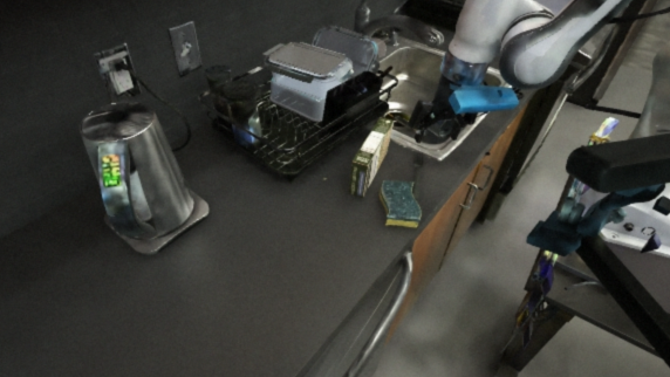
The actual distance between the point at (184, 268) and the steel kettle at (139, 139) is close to twenty-four centimetres.
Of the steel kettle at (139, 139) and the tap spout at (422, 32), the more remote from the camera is the tap spout.
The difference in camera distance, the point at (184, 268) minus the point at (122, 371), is thirteen centimetres.
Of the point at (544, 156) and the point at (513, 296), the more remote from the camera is the point at (544, 156).
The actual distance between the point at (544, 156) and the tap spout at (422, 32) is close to one hundred seventy centimetres.
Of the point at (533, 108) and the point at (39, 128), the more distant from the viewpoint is the point at (533, 108).
